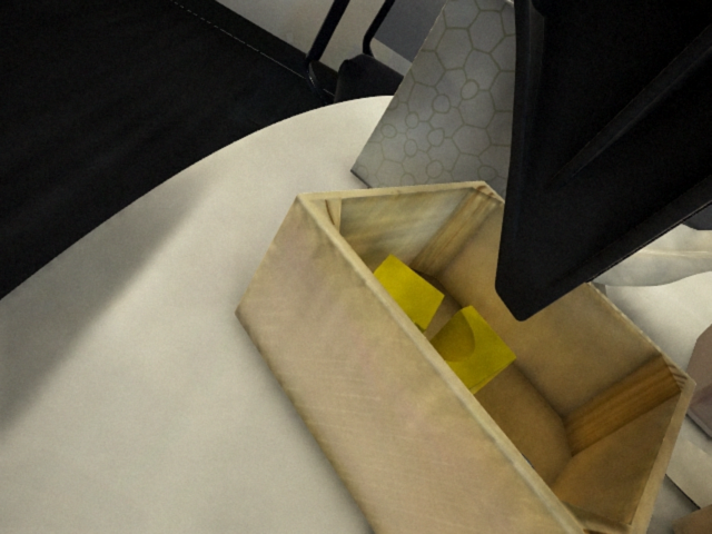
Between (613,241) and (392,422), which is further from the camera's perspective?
(392,422)

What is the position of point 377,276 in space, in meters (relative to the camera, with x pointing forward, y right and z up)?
(0.190, 0.009, -0.004)

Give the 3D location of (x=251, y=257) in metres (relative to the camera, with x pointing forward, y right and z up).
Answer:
(0.212, -0.047, 0.004)

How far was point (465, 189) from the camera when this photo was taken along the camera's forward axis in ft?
0.746

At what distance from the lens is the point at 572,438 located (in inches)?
8.75

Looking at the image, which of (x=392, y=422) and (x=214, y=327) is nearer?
(x=392, y=422)

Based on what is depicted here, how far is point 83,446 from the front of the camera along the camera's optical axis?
0.127 meters

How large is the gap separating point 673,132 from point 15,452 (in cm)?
17.3

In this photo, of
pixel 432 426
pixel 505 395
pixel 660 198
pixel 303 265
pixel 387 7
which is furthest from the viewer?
pixel 387 7

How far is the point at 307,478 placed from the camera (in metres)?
0.152

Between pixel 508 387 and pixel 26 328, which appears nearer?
pixel 26 328

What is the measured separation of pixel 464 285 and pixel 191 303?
0.146 metres

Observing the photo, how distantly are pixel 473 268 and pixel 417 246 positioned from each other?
0.110 feet

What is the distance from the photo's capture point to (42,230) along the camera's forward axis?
1.069 meters

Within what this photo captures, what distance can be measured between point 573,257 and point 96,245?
0.534 ft

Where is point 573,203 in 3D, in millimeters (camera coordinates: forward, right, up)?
(116, 54, 16)

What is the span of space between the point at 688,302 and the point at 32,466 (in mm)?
567

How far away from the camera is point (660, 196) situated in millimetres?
104

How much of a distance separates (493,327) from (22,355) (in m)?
0.206

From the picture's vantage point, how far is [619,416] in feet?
0.672

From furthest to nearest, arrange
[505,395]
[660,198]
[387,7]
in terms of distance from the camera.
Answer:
1. [387,7]
2. [505,395]
3. [660,198]

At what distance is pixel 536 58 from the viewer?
0.113m

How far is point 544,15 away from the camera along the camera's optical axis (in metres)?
0.113
